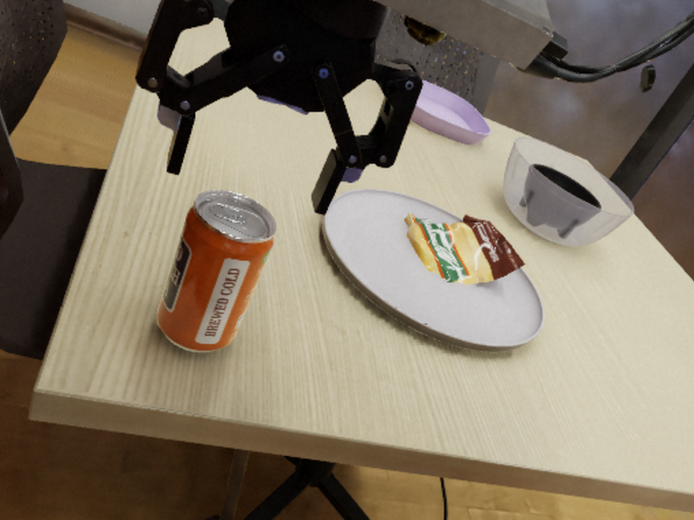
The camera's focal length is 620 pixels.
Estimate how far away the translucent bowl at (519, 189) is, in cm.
86.3
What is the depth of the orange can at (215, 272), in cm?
42.7
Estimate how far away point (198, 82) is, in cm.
32.9
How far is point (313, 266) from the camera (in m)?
0.589
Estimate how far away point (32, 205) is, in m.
0.931
